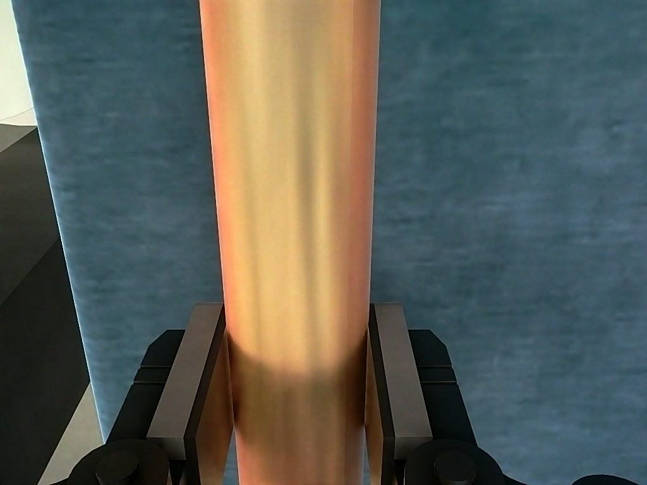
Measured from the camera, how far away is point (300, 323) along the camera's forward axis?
96 millimetres

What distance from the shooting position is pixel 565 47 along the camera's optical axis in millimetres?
133

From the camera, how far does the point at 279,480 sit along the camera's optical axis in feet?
0.367

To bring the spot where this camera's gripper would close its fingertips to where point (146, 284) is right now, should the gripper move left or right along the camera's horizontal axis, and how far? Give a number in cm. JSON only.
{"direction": "left", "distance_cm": 4.0}

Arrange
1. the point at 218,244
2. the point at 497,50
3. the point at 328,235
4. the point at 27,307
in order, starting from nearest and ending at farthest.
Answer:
the point at 328,235
the point at 497,50
the point at 218,244
the point at 27,307

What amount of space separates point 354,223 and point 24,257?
1.375ft

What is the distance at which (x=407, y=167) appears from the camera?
14.5 centimetres

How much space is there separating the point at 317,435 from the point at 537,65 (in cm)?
8.9

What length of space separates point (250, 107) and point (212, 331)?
0.041 m

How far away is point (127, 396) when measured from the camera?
3.83 inches

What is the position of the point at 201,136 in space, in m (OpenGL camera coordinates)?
(-0.028, 0.024, -0.142)

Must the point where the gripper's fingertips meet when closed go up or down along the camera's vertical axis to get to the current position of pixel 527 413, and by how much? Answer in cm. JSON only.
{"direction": "down", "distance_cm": 2.6}

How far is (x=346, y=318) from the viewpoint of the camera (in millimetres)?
100

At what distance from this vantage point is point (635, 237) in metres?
0.153

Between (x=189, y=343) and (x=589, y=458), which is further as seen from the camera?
(x=589, y=458)

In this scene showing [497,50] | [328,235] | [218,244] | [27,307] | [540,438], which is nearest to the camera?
[328,235]

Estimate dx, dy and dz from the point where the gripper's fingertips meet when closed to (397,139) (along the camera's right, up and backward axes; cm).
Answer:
(2.1, 4.6, -2.6)

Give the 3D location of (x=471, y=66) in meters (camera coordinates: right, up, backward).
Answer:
(0.032, 0.038, -0.135)

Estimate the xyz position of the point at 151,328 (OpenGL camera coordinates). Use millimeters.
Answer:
(-45, -22, -164)

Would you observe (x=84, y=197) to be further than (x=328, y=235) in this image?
Yes

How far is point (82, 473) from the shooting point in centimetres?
7.7

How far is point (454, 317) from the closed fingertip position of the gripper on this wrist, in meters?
0.061

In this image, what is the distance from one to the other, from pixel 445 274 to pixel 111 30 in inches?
3.73

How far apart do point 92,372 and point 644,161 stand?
15.0cm

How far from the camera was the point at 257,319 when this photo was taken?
98 mm

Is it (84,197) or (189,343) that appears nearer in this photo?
(189,343)
